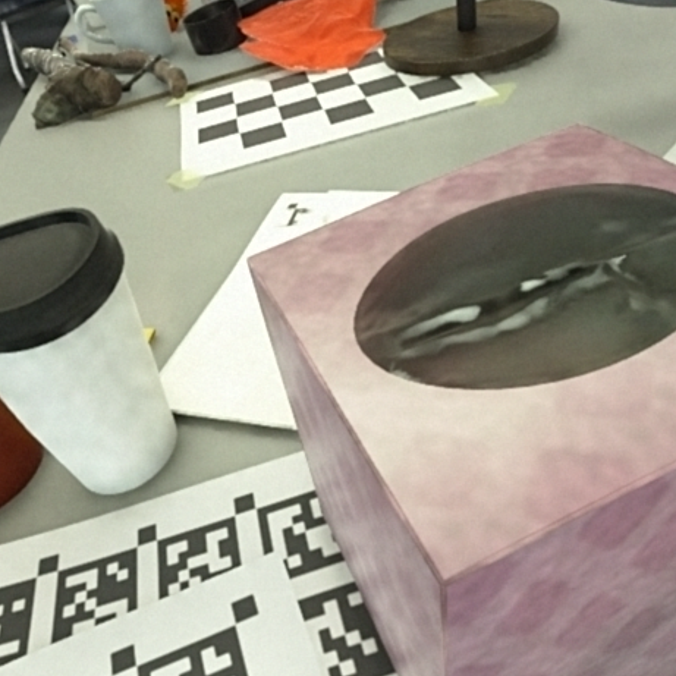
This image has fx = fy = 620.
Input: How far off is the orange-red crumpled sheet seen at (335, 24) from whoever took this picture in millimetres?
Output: Somewhere near 724 mm.
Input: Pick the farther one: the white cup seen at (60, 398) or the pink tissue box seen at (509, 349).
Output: The white cup is the more distant one.
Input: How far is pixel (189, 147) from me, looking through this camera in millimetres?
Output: Close to 600 mm.
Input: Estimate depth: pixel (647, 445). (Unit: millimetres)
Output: Close to 107 mm.
